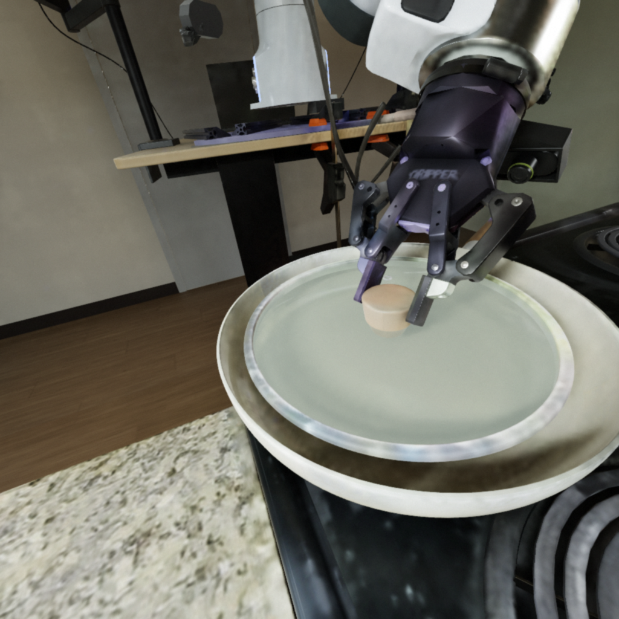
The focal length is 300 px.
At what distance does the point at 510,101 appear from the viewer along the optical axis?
19.4 centimetres

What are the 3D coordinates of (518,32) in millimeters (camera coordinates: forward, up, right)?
(178, 166, 125)

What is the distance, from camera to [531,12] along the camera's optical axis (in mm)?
176

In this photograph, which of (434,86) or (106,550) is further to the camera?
(106,550)

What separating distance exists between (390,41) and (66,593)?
1.485 ft

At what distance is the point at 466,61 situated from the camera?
19.2cm

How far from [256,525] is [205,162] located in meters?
0.619

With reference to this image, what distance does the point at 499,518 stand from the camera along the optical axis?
16.8cm

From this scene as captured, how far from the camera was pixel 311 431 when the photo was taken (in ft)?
0.559

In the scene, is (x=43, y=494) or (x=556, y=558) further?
(x=43, y=494)

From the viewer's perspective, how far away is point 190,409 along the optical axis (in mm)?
1412

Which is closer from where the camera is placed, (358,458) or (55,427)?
(358,458)

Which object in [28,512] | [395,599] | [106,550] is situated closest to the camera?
[395,599]

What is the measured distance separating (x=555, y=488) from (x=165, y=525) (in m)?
0.268

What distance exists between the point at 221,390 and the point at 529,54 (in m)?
1.537

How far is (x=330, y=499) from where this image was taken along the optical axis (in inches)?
7.42

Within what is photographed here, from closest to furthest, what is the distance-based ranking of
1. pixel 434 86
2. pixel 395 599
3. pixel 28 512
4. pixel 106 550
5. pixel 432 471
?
pixel 395 599 → pixel 432 471 → pixel 434 86 → pixel 106 550 → pixel 28 512

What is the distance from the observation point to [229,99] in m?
1.223

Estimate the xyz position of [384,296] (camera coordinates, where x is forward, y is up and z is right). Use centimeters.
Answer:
(24.1, 1.1, 6.1)

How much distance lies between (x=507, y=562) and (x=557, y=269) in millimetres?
374

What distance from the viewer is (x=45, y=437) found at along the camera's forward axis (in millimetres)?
1365

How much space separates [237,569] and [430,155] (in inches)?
13.11

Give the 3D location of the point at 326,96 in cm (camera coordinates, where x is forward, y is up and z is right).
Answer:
(20.9, 15.0, 1.2)
